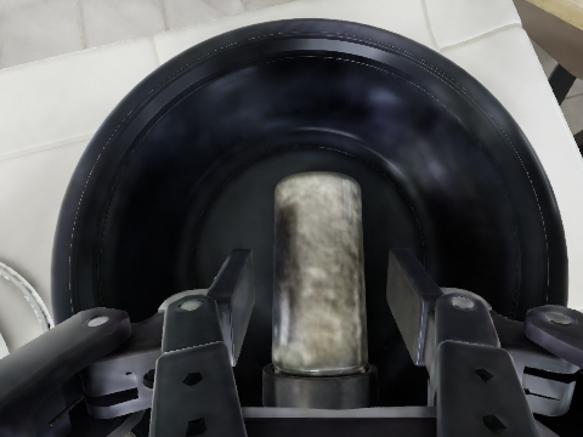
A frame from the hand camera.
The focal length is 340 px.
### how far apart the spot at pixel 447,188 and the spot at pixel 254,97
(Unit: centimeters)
The Euclidean distance from the spot at pixel 447,188 to the spot at pixel 254,97 measures 9.8 centimeters.

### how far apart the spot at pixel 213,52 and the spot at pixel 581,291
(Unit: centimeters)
The Euclidean distance from the spot at pixel 213,52 to the spot at pixel 581,291 measures 19.9 centimeters.

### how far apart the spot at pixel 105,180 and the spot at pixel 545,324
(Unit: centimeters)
The Euclidean distance from the spot at pixel 105,180 to the spot at pixel 545,324 measures 13.9 centimeters.

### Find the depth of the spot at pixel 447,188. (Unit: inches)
The range from the camera to the spot at pixel 447,188 is 6.0 inches.

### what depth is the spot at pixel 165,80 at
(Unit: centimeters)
The depth of the spot at pixel 165,80 is 13.0 centimeters.

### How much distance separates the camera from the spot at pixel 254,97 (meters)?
The spot at pixel 254,97 appears at a camera distance of 0.157 meters.

